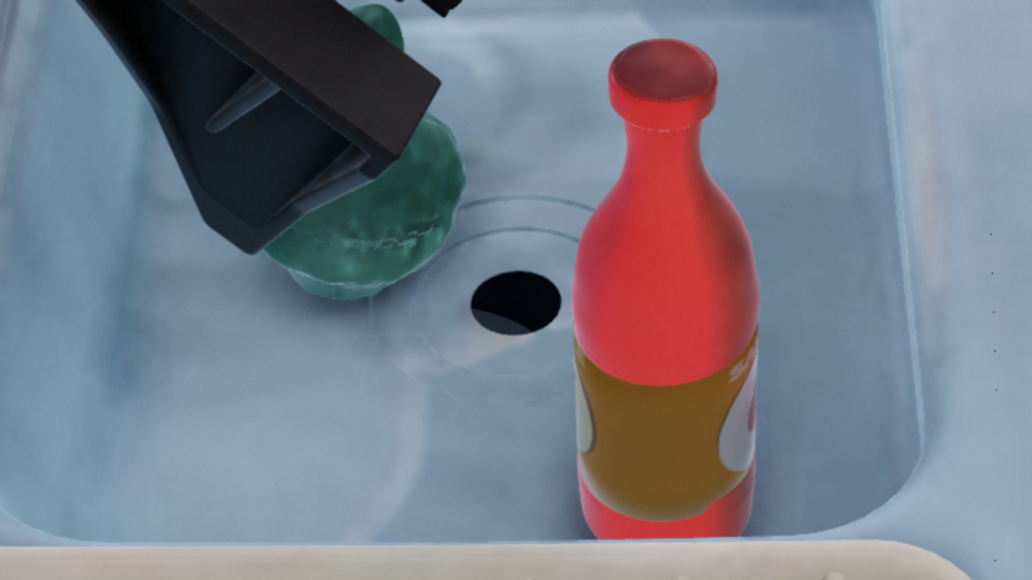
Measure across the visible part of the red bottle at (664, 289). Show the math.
Actual size ~ 3.3 cm
Edge pixels: (571, 289), (759, 289)
Size in pixels = 759 - 571 = 188 px
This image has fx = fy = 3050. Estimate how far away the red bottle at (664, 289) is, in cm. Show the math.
Depth = focal length * actual size / size in pixels = 3050 * 3.3 / 188 = 53.5 cm
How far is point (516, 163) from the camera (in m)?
0.653
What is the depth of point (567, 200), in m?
0.645
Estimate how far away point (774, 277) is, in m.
0.626
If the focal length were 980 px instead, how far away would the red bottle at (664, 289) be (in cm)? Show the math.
Depth = focal length * actual size / size in pixels = 980 * 3.3 / 188 = 17.2 cm
